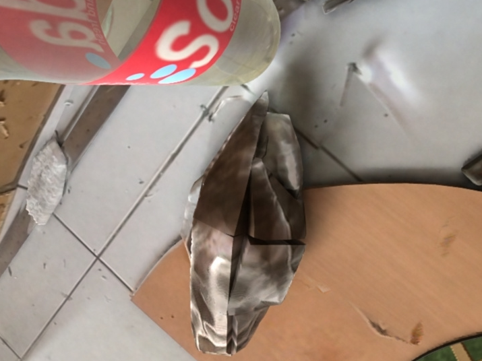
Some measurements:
estimated width of the crumpled brown cloth located at [243, 181]	12.1 centimetres
the white scrap located at [50, 189]-the crumpled brown cloth located at [243, 181] closer to camera	The crumpled brown cloth
estimated 3D distance, the crumpled brown cloth located at [243, 181] to the white scrap located at [50, 189]	28.1 centimetres
the crumpled brown cloth located at [243, 181] tip-to-tip length	18.4 centimetres
